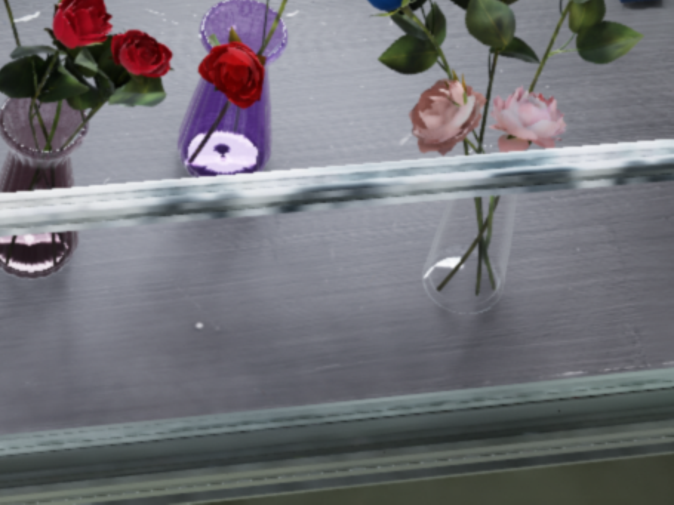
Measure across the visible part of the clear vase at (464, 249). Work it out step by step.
Real size ≈ 8.2 cm
Opposite edges: (432, 244), (507, 257)
Size in the image = √((507 - 432)² + (257 - 244)²) = 76 px
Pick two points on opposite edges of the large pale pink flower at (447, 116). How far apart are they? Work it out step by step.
Real size ≈ 7.5 cm
Opposite edges: (445, 153), (449, 80)
Size in the image = √((449 - 445)² + (153 - 80)²) = 73 px
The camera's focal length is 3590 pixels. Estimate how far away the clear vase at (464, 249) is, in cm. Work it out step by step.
Distance from the camera = focal length · real size / size in the image = 3590 · 8.2 / 76 = 387.3 cm
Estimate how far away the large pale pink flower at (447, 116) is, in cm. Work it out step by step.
Distance from the camera = focal length · real size / size in the image = 3590 · 7.5 / 73 = 368.8 cm
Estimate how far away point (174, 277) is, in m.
3.857
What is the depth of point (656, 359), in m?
3.840
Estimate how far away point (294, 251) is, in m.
3.895
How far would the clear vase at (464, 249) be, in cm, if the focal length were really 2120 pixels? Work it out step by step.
Distance from the camera = focal length · real size / size in the image = 2120 · 8.2 / 76 = 228.7 cm
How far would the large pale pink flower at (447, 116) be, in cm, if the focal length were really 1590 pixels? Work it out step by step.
Distance from the camera = focal length · real size / size in the image = 1590 · 7.5 / 73 = 163.4 cm
